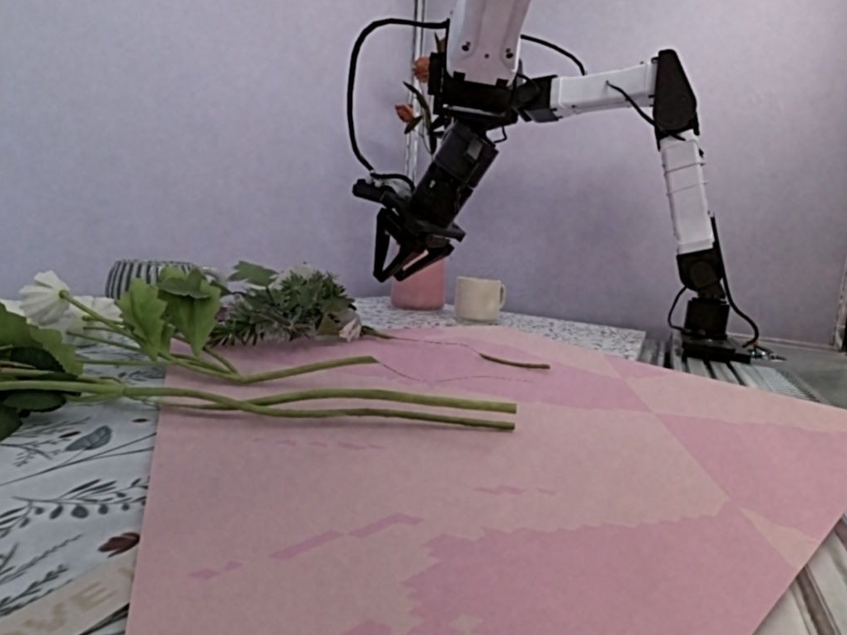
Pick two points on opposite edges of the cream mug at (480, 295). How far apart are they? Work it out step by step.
Physical span ≈ 8.7 cm
Opposite edges: (477, 322), (482, 278)
Span in pixels = √((482 - 477)² + (322 - 278)²) = 44 px
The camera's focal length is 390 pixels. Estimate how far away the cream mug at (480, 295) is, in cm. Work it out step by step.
Depth = focal length × physical span / span in pixels = 390 × 8.7 / 44 = 77.1 cm
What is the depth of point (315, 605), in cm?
12.5
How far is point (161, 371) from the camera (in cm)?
34.3
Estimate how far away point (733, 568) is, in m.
0.151
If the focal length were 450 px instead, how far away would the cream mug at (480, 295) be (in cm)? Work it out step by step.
Depth = focal length × physical span / span in pixels = 450 × 8.7 / 44 = 89.0 cm
